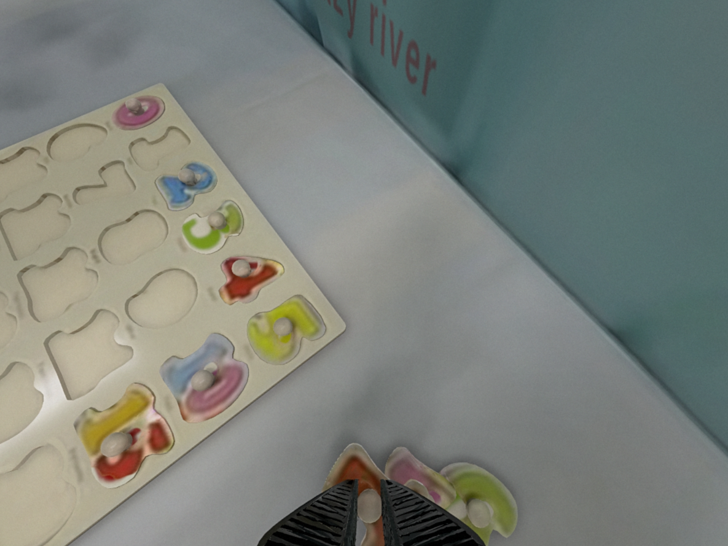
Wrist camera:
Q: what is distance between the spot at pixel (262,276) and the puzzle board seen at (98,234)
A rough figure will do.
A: Straight line: 13 centimetres.
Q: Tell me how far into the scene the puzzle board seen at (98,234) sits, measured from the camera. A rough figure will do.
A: I'd say 21 centimetres.
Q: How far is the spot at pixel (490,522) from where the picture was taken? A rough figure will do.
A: Maybe 15 centimetres.
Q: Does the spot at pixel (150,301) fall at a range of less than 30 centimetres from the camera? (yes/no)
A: Yes.
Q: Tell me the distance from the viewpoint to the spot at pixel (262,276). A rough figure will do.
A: 20 centimetres.
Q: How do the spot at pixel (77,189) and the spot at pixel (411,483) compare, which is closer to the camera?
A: The spot at pixel (411,483) is closer.
